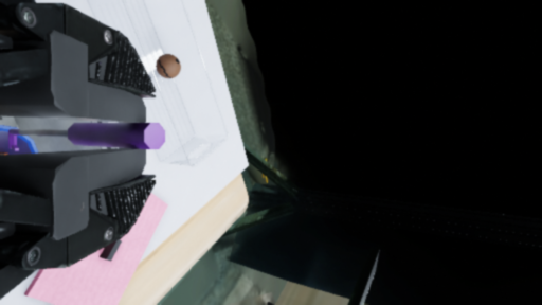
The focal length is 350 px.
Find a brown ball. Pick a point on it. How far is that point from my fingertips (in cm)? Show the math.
Where the fingertips would meet: pixel (138, 135), depth ≈ 19.4 cm
Brown ball: pixel (174, 68), depth ≈ 51.8 cm
Ahead = object depth − fingertip depth = 51.8 − 19.4 = 32.4 cm
Right of the fingertips ≈ -7.0 cm
Down from the fingertips ≈ -11.5 cm
Distance = √(ahead² + right² + down²) = √(32.4² + (-7.0)² + (-11.5)²) = 35.1 cm
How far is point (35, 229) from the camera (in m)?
0.112
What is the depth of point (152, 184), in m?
0.186
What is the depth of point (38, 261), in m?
0.108
